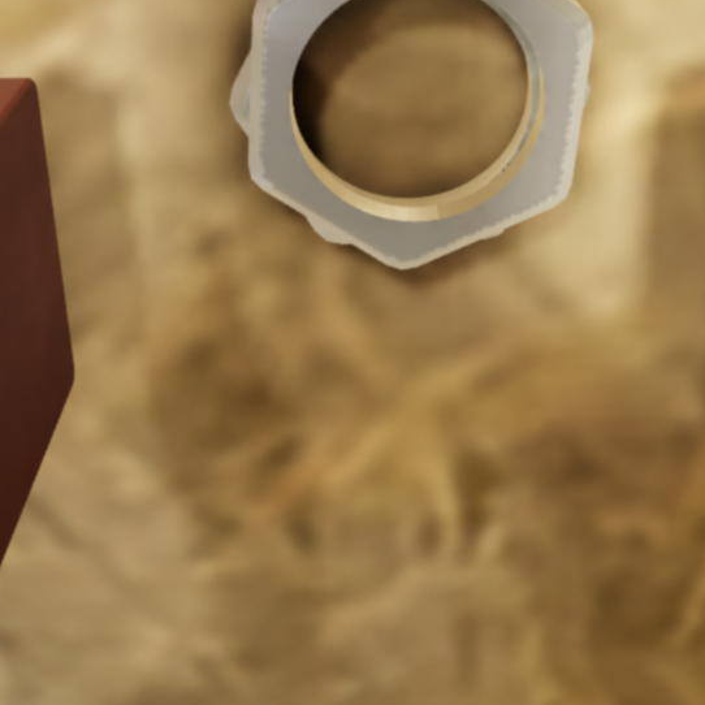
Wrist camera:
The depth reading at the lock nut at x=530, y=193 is 10.1 cm.
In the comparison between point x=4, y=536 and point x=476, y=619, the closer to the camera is point x=4, y=536.
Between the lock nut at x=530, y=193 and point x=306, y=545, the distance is 4.6 cm.
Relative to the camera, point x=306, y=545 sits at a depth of 12.9 cm.
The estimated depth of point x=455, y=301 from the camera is 11.5 cm.
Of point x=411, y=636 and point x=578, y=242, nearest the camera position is point x=578, y=242.
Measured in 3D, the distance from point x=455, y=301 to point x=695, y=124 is 2.6 cm.
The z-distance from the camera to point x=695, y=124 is 10.6 cm.
